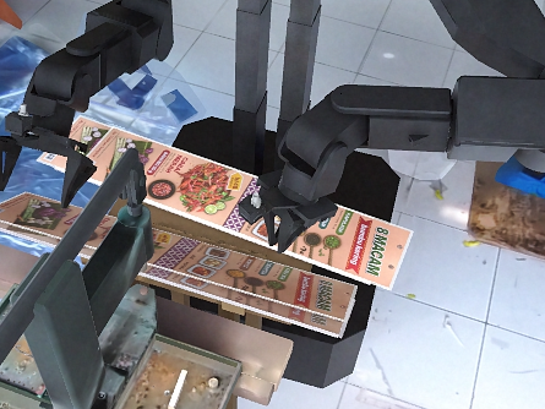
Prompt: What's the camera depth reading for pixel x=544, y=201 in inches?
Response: 81.6 in

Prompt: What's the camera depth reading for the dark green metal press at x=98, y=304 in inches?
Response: 30.6 in

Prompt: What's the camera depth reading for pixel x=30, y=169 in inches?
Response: 77.2 in

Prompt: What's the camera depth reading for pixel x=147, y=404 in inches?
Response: 34.3 in

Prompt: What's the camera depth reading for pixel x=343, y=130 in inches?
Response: 33.1 in

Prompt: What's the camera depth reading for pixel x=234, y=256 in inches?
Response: 41.5 in

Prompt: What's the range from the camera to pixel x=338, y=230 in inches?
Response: 43.4 in

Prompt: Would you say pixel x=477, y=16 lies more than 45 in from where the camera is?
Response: no

